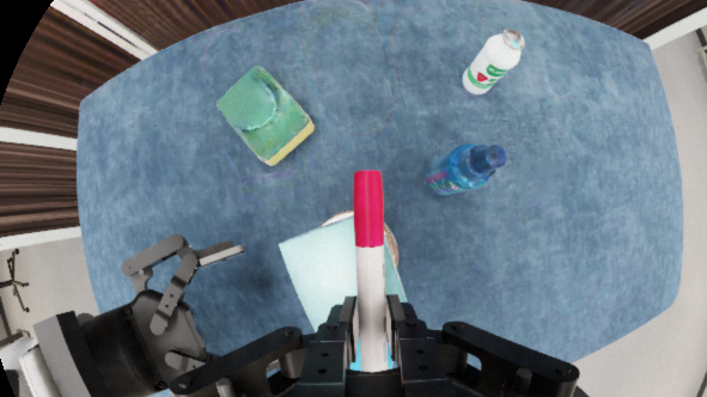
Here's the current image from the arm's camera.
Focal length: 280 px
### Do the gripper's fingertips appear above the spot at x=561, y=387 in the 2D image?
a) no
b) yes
b) yes

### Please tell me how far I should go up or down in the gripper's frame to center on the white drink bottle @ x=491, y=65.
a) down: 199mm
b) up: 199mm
b) up: 199mm

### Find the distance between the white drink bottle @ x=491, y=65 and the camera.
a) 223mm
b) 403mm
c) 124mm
a) 223mm

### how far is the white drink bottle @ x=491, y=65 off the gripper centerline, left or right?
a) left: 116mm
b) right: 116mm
b) right: 116mm

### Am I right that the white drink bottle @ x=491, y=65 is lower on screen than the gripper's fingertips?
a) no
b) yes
a) no

